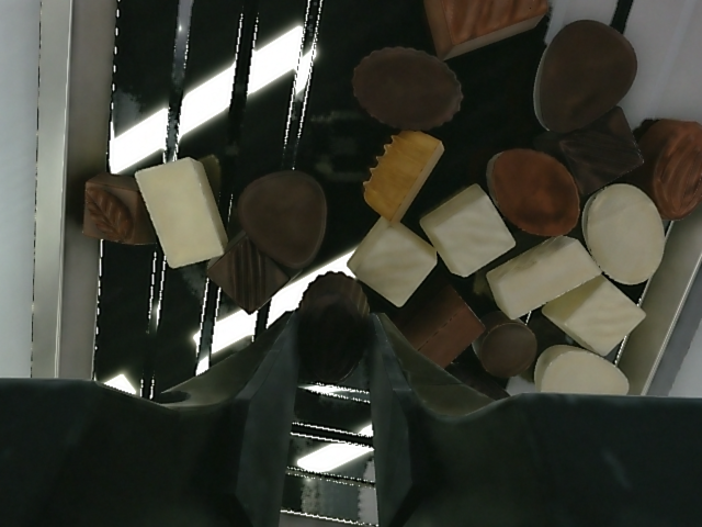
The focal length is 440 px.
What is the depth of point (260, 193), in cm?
15.5
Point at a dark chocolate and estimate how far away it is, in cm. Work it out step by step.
Location: (570, 92)
Edge pixels: (547, 45), (610, 108)
Size in the image = √((610 − 547)² + (108 − 45)²) = 89 px
True size ≈ 3.1 cm
Depth = focal length × true size / size in the image = 440 × 3.1 / 89 = 15.3 cm
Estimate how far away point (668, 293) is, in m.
0.18
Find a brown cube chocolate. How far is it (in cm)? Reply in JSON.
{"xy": [121, 223], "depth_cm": 15.6}
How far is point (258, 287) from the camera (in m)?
0.16
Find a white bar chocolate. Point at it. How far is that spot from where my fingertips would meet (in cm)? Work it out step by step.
Where the fingertips would meet: at (333, 307), depth ≈ 14.5 cm
White bar chocolate: at (177, 209), depth ≈ 15.9 cm
Forward = object depth − fingertip depth = 15.9 − 14.5 = 1.4 cm
Right of the fingertips ≈ -5.7 cm
Down from the fingertips ≈ -3.4 cm
Total distance = √(forward² + right² + down²) = √(1.4² + (-5.7)² + (-3.4)²) = 6.8 cm
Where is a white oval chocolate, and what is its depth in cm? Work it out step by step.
Location: (622, 257)
Edge pixels: (586, 246), (661, 221)
Size in the image = √((661 − 586)² + (246 − 221)²) = 79 px
True size ≈ 2.8 cm
Depth = focal length × true size / size in the image = 440 × 2.8 / 79 = 15.6 cm
